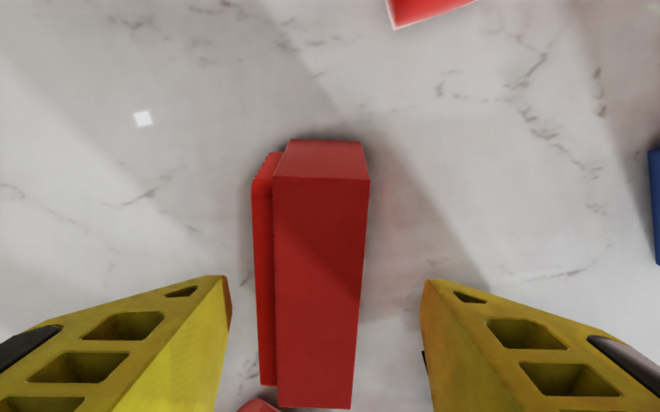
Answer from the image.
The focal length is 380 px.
1. I'm trying to figure out how much farther back the surface at (320, 42) is than the surface at (543, 321). Any idea? Give it in metres.
0.022 m
2. The surface at (171, 186) — depth? Give it in metres.
0.108 m
3. How far apart are the surface at (543, 321) and the surface at (328, 285) in real space, point to point? Give it in metres.
0.042 m
4. distance camera the surface at (44, 183)
Give it in metres.
0.108 m
5. Is the surface at (328, 285) less than 0.04 m out from the lens?
no
6. need distance the surface at (356, 141) to the surface at (44, 183)
Give it in metres.
0.089 m
7. Please give distance of the surface at (171, 186) from the surface at (324, 184). Give it in metres.
0.056 m
8. From the camera, how far is the surface at (356, 141)? Give it in metres.
0.101 m
